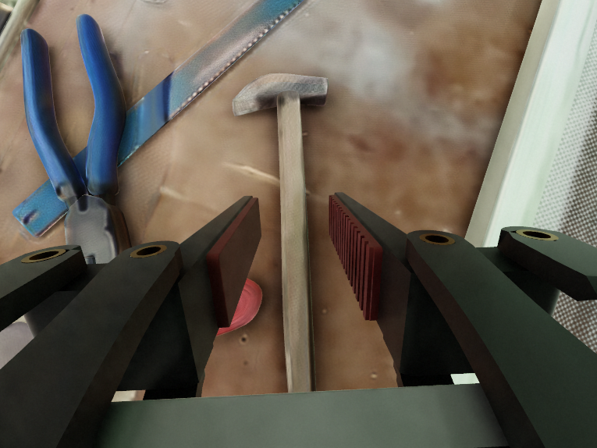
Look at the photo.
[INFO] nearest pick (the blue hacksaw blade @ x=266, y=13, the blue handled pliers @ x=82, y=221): The blue handled pliers.
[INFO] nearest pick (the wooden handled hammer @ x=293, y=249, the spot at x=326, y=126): The wooden handled hammer @ x=293, y=249.
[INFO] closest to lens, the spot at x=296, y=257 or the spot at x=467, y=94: The spot at x=296, y=257.
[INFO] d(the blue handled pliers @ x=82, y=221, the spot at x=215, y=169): 8.8 cm.
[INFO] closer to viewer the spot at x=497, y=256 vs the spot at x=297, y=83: The spot at x=497, y=256.
